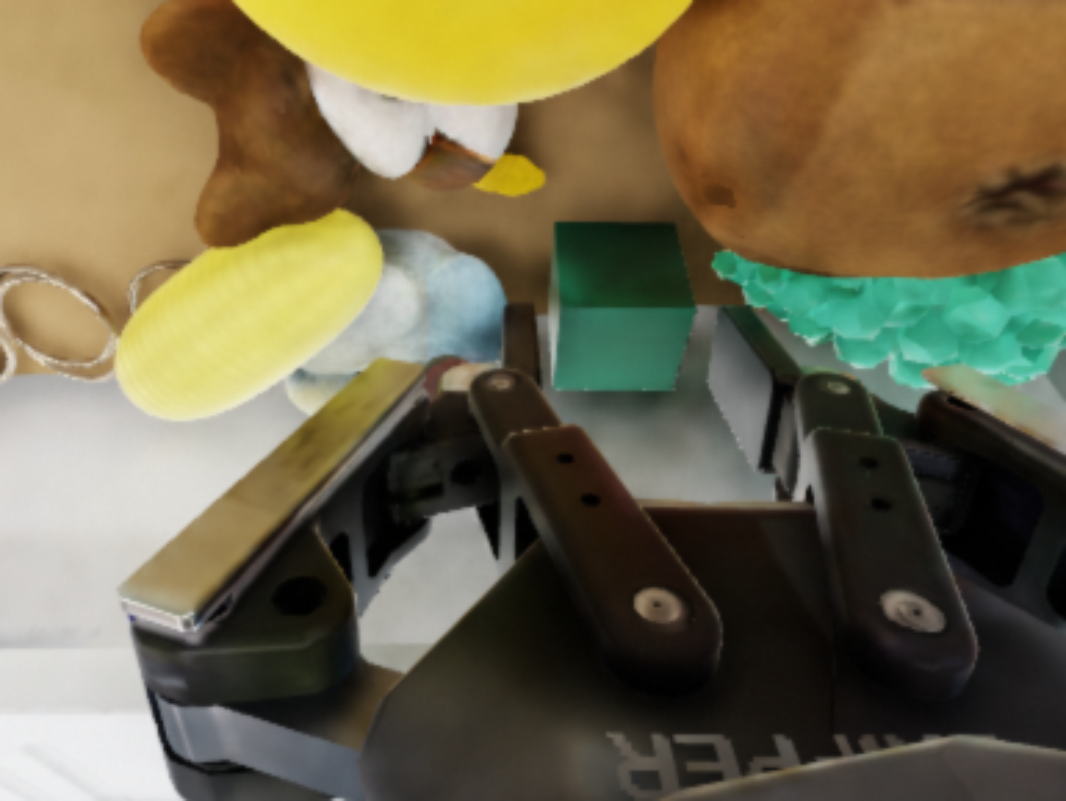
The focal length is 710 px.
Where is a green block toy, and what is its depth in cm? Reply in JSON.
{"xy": [635, 311], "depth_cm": 15.3}
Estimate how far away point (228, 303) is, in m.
0.14
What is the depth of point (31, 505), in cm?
17.9
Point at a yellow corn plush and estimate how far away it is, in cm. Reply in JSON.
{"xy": [231, 317], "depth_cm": 14.5}
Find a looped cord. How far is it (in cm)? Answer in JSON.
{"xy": [103, 314], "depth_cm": 17.5}
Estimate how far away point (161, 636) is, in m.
0.07
